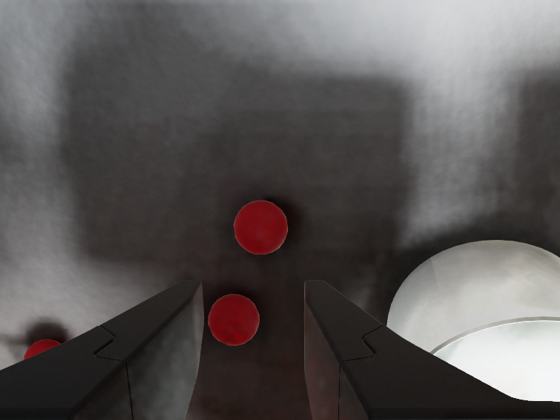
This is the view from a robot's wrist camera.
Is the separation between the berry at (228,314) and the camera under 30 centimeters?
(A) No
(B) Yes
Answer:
(B)
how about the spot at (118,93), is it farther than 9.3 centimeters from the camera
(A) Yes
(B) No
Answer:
(A)
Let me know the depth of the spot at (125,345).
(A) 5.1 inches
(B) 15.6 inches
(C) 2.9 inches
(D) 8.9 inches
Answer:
(A)
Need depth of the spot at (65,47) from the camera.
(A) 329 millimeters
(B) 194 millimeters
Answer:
(B)
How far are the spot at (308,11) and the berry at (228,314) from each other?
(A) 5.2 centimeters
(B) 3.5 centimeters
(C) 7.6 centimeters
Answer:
(C)
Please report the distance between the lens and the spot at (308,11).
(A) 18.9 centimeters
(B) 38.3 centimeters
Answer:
(A)
